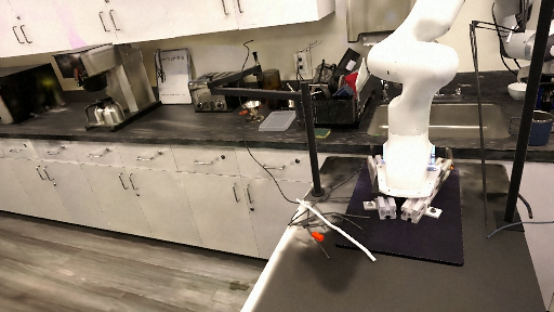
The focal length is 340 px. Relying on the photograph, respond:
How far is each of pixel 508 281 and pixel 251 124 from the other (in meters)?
1.303

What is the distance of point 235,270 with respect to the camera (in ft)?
6.870

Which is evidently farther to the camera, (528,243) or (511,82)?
(511,82)

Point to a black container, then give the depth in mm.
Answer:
(322,112), 1501 mm

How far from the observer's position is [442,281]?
776 mm

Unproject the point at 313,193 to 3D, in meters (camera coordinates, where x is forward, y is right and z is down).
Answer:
(1.145, 0.121, 0.124)

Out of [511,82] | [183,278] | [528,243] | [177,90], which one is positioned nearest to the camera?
[528,243]

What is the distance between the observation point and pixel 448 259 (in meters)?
0.812

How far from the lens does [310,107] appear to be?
100.6cm

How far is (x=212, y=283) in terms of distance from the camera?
79.91 inches

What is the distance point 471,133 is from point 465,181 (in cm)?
66.6

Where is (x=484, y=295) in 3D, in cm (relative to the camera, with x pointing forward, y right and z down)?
(72.9, 43.9, 29.4)

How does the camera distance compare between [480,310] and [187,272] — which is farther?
[187,272]

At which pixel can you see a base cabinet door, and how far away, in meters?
[157, 208], 2.149 meters

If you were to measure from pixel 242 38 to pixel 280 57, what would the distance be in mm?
258

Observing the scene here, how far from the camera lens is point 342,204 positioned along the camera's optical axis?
1086mm

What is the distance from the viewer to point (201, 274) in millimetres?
2106

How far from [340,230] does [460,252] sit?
0.294 meters

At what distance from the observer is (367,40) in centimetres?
164.1
